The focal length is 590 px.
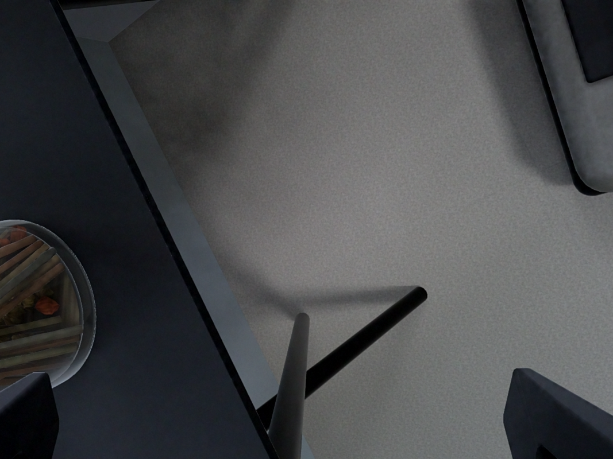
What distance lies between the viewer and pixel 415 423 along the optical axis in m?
1.08

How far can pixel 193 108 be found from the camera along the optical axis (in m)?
1.14

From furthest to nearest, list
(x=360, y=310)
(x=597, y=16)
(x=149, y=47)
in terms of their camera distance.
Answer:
(x=149, y=47), (x=360, y=310), (x=597, y=16)

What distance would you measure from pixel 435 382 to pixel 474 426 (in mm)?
98

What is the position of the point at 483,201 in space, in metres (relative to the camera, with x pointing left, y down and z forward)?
(-0.286, -0.045, 0.968)

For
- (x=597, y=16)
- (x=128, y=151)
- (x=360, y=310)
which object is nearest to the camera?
(x=128, y=151)

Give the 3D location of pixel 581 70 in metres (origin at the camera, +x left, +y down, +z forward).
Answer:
(-0.325, -0.188, 0.709)

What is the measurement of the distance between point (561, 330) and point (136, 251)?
82.3 cm

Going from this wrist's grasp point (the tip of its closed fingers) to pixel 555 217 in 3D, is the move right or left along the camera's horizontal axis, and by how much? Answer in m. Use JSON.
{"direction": "right", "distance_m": 0.391}

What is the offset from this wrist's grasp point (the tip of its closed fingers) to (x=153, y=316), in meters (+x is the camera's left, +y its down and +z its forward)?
(0.080, 0.016, 0.208)

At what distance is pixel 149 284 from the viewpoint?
0.32 metres

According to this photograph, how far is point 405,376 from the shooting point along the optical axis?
1.07 metres

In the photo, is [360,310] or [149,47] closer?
[360,310]

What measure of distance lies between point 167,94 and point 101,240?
2.881ft

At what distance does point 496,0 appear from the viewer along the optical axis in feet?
2.99

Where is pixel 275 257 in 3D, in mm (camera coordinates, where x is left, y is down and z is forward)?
(59, 53, 1124)

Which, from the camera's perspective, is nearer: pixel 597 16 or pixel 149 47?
pixel 597 16

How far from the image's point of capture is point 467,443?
104.7 cm

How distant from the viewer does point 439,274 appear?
3.328ft

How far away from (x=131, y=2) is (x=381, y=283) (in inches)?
24.85

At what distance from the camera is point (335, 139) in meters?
1.04

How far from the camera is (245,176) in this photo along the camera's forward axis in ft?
3.67

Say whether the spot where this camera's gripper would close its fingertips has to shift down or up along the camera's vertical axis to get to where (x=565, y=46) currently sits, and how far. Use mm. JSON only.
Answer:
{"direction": "up", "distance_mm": 250}

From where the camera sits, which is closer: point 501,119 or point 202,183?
point 501,119

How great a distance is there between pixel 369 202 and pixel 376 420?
40.7 cm

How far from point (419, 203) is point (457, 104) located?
173mm

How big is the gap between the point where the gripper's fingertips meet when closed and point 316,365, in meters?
0.69
